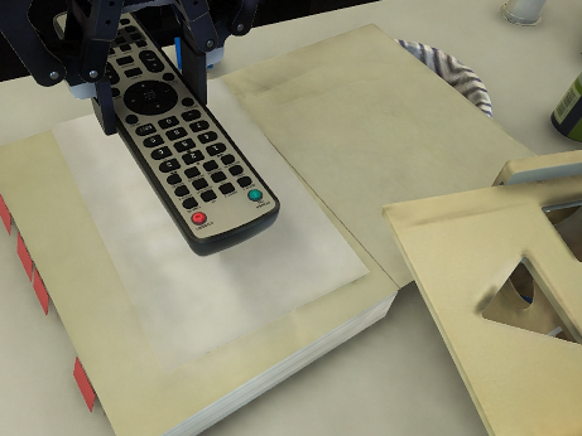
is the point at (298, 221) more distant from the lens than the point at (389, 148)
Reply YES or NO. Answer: NO
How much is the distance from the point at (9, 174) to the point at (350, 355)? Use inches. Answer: 10.3 in
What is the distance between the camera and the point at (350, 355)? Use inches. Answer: 13.7 in
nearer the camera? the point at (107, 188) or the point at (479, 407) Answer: the point at (479, 407)
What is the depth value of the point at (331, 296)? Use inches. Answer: 12.9 in
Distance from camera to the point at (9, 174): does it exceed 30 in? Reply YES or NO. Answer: NO
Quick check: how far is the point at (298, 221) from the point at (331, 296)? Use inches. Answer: 2.4 in
